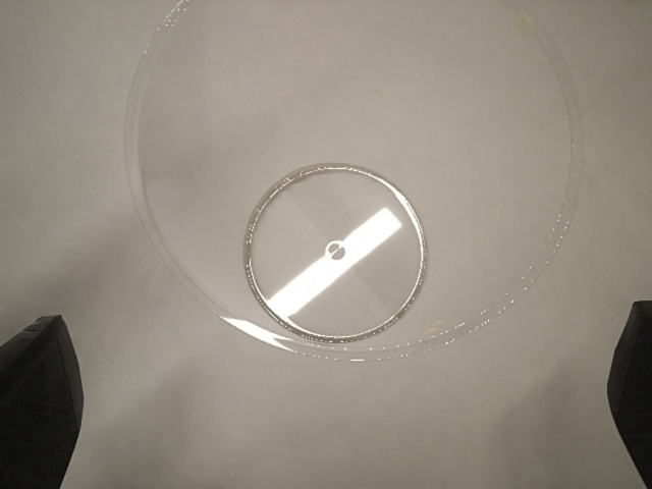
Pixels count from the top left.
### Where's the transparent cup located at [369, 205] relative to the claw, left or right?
right

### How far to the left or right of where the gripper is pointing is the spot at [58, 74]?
85 mm left

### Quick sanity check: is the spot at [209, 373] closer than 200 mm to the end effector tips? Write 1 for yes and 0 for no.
1

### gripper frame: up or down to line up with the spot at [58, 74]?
up

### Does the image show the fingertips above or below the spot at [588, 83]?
below

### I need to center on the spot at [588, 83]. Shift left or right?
right

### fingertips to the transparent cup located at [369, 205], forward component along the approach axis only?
82 mm

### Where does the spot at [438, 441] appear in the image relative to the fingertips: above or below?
below

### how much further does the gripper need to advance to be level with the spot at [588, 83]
109 mm

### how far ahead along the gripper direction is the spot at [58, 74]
111 mm

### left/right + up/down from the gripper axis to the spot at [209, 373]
36 mm left and 45 mm down

